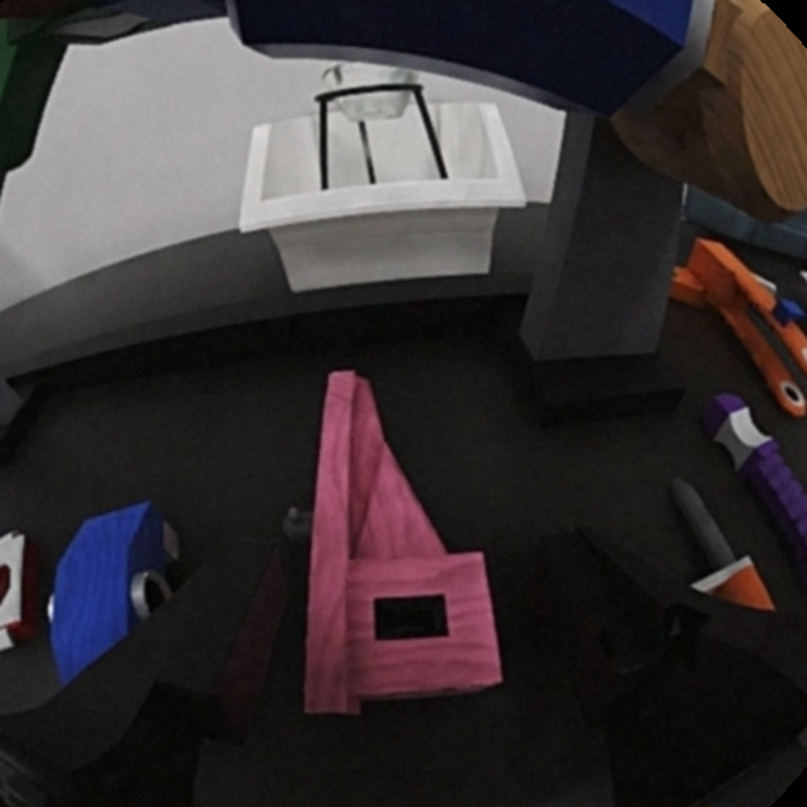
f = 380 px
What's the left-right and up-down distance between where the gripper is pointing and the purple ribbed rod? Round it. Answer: Right 14 cm; up 2 cm.
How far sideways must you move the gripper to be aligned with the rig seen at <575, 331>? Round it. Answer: Right 7 cm.
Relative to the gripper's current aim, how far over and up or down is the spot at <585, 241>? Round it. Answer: Right 6 cm; up 9 cm.
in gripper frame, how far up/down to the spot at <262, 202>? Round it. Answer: Up 12 cm.
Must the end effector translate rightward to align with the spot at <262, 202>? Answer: No.
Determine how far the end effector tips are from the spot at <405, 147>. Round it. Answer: 39 cm.
